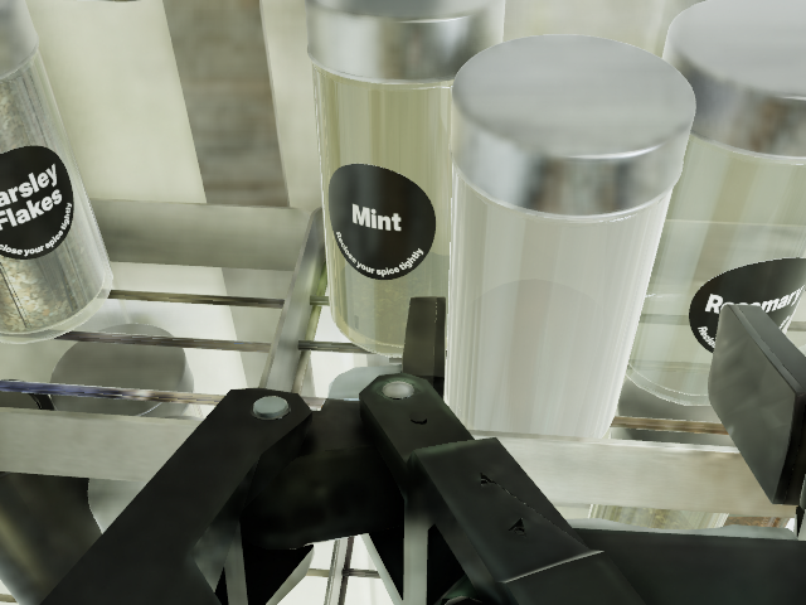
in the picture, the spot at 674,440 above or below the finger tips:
Below.
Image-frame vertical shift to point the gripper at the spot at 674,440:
Down.
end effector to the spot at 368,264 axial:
32 mm.
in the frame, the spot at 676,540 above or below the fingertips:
Below.
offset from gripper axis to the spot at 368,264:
45 mm to the left, 2 mm up.
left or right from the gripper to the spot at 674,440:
Right.
